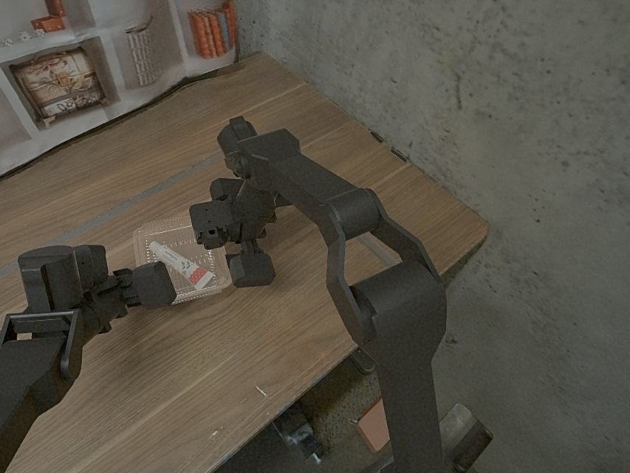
(1) Estimate depth: point (241, 100).
(1) 99.9 cm
(2) 217.8 cm
(3) 474.7 cm
(4) 45.8 cm
Solution: (1) 99.9 cm
(2) Depth to point (524, 16), please.
(1) 288.4 cm
(2) 61.3 cm
(3) 102.8 cm
(4) 172.1 cm
Solution: (2) 61.3 cm
(3) Range to point (541, 9)?
(1) 17.9 cm
(2) 59.3 cm
(3) 26.7 cm
(4) 39.8 cm
Solution: (2) 59.3 cm
(4) Of the two, point (509, 454) and point (617, 171), which is closest to the camera?
(1) point (509, 454)
(2) point (617, 171)
Solution: (2) point (617, 171)
(5) Distance between point (241, 100) and point (541, 9) please
(1) 109.3 cm
(2) 63.0 cm
Solution: (2) 63.0 cm
(6) Point (193, 157) or point (224, 331), which one's closer?
(1) point (193, 157)
(2) point (224, 331)
Solution: (2) point (224, 331)
(7) In the actual world, point (617, 171) is how far from point (193, 157)?
(1) 296.9 cm
(2) 597.7 cm
(3) 147.5 cm
(4) 73.2 cm
Solution: (4) 73.2 cm
